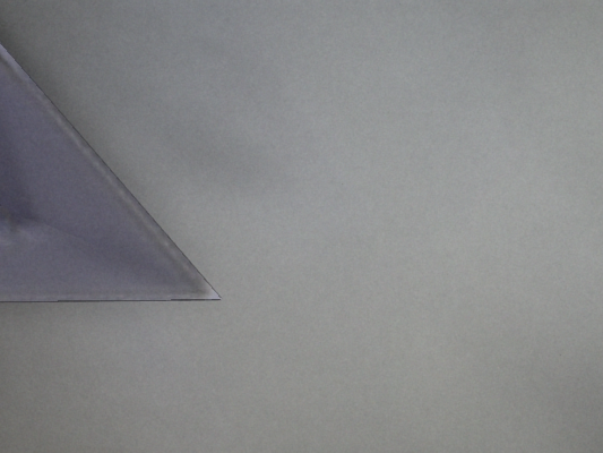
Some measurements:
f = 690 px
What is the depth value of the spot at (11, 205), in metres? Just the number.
0.225
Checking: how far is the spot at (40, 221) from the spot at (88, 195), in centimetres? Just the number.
2.7
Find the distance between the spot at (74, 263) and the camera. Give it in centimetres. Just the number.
20.3
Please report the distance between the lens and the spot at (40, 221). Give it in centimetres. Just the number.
22.2
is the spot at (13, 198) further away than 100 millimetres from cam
yes
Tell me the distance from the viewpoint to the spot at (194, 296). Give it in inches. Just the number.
7.7
